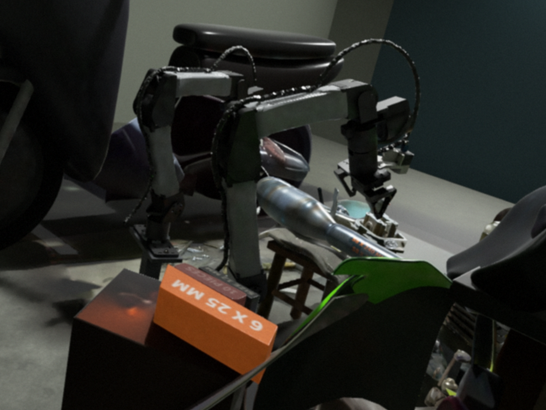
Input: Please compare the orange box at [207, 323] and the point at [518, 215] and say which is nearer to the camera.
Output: orange box at [207, 323]
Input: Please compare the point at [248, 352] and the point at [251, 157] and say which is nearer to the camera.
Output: point at [248, 352]
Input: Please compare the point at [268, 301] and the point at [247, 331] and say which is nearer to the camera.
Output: point at [247, 331]
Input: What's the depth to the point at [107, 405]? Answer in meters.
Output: 0.597
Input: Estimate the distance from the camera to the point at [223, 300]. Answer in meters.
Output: 0.600
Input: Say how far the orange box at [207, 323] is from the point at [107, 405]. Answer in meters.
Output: 0.159
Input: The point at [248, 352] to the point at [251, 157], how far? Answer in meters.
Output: 0.465
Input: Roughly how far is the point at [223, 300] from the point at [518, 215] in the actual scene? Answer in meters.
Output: 0.438
